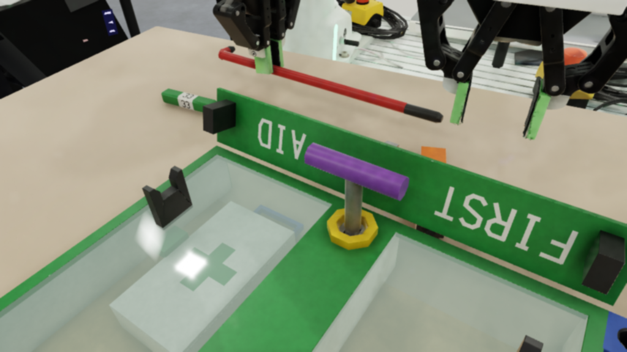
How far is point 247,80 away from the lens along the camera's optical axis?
1.970 feet

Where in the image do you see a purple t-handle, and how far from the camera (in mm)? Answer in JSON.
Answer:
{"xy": [371, 176], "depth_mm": 256}

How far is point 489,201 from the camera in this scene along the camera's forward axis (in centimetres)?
26.8

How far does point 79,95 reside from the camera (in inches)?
22.97

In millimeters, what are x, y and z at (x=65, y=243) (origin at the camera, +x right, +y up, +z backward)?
(-219, -60, -373)

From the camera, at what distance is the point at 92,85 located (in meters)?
0.61

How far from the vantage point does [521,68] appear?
89.9 cm

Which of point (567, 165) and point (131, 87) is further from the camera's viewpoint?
point (131, 87)

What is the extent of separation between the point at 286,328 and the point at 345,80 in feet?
1.35

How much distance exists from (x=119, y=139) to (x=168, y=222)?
228 millimetres

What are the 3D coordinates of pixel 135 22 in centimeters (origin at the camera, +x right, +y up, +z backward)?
(-75.4, 65.2, -179.0)

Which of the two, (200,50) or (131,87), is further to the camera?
(200,50)

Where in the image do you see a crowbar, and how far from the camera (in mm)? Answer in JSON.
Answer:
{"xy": [294, 75], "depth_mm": 509}

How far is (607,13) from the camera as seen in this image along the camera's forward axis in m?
0.17

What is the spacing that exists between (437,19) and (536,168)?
0.22m

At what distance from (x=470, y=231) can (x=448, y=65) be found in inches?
4.83

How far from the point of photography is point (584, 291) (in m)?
0.26

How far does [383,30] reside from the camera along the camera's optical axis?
1.02 meters

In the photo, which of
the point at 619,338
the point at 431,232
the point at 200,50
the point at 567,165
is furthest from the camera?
the point at 200,50

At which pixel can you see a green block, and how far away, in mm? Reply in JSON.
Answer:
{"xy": [183, 101], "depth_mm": 536}
